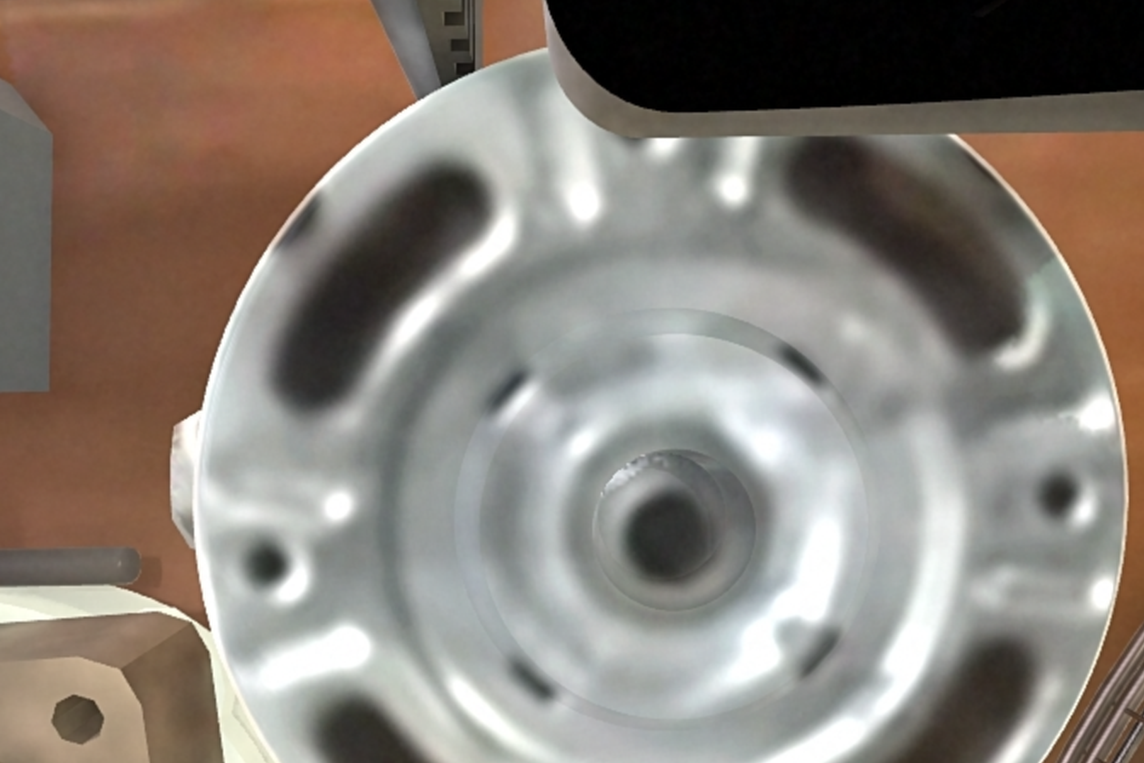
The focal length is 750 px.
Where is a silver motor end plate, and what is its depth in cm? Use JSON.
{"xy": [722, 455], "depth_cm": 7.3}
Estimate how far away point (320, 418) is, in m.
0.076
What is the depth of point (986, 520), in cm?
7.8
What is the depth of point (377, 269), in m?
0.075
